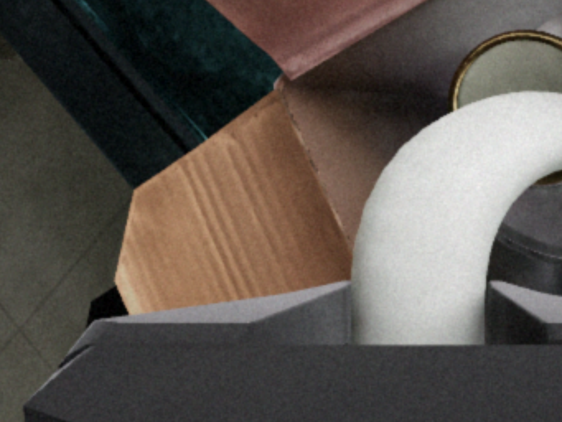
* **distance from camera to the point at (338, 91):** 10.6 inches
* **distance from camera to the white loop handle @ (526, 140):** 5.9 inches
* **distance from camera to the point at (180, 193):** 10.4 inches
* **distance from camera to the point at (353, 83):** 10.7 inches
